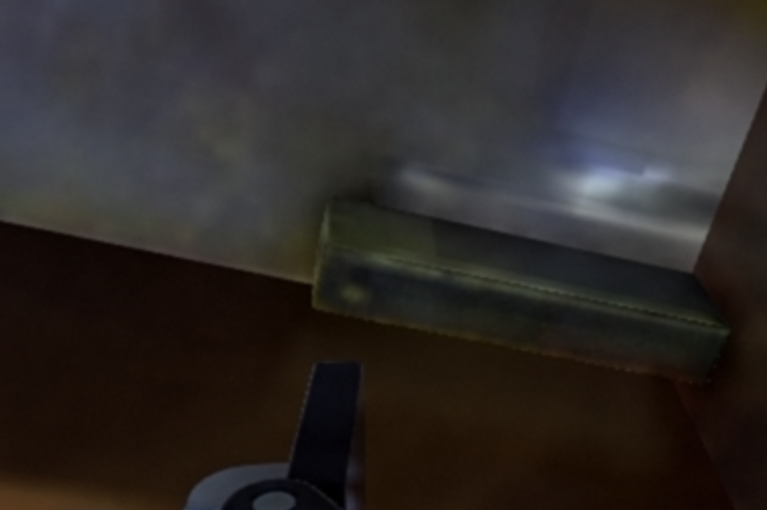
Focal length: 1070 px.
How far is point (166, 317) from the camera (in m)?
0.31
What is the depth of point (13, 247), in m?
0.33
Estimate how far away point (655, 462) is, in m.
0.32
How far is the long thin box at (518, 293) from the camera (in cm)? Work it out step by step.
Physical size ≈ 12.6 cm
Opposite edges: (316, 250), (725, 338)
Size in the image = √((725 - 316)² + (338 - 250)²) = 418 px
Distance from the camera = focal length × physical size / size in the image = 1070 × 12.6 / 418 = 32.3 cm
